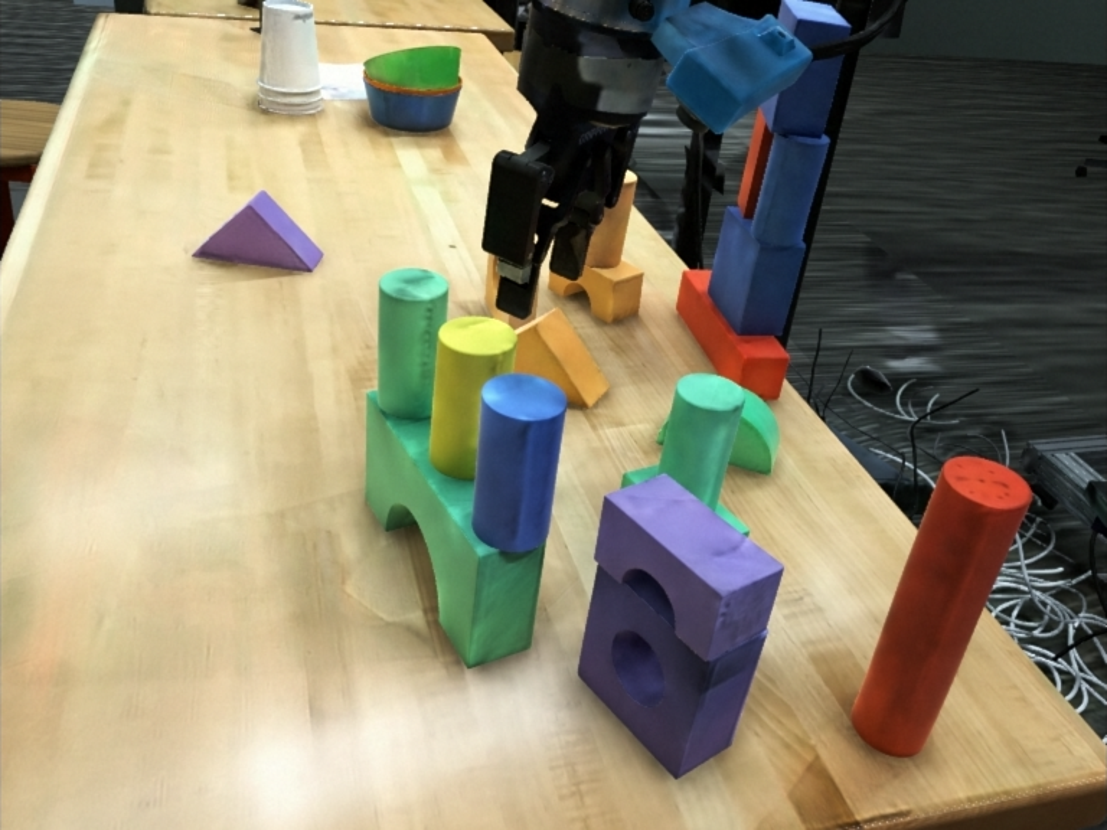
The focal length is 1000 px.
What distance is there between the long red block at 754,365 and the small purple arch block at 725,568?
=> 13.9 inches
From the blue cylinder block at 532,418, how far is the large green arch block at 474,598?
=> 4.1 inches
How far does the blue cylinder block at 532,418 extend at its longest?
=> 3.3 inches
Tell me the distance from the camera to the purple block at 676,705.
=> 17.6 inches
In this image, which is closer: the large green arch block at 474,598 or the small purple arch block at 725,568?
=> the small purple arch block
